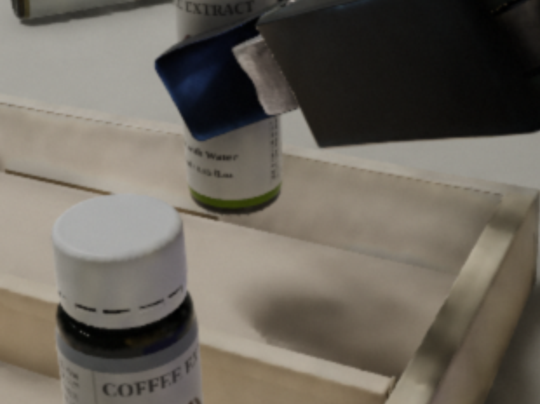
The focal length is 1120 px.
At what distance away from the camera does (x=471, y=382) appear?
24.8 cm

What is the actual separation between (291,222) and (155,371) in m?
0.150

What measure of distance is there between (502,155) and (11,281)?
17.7 centimetres

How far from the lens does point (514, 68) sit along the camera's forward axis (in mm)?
161

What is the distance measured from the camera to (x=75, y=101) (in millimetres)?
422

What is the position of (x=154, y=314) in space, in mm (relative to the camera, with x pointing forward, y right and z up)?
(173, -18, -17)

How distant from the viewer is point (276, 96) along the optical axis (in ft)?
0.731

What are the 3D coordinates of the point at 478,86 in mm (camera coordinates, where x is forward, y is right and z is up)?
(167, 30, 17)

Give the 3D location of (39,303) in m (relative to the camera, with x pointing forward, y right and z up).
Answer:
(0.257, -0.053, -0.024)

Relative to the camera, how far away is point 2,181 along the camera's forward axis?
360mm

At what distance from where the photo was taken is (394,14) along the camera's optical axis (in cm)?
17.1

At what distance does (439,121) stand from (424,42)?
0.046 feet

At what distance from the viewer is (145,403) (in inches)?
7.03

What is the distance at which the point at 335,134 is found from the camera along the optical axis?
0.202m

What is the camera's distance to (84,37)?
48.5 centimetres
